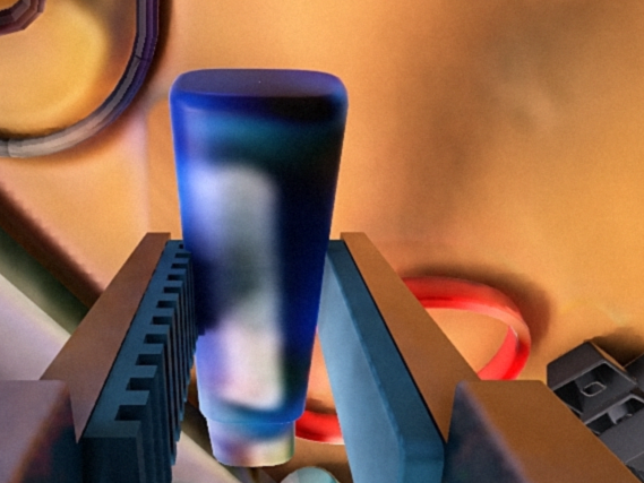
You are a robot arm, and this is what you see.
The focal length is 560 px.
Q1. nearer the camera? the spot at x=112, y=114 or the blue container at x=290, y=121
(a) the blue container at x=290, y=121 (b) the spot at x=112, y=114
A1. (a)

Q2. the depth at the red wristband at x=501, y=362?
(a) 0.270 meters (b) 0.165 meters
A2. (b)

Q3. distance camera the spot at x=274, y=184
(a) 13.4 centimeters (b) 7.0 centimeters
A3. (b)

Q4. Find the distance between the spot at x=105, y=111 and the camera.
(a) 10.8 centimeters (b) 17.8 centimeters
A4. (a)

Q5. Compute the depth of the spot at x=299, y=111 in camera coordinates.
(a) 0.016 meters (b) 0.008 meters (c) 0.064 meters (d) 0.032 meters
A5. (c)

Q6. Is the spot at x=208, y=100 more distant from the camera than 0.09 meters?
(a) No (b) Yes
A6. (a)

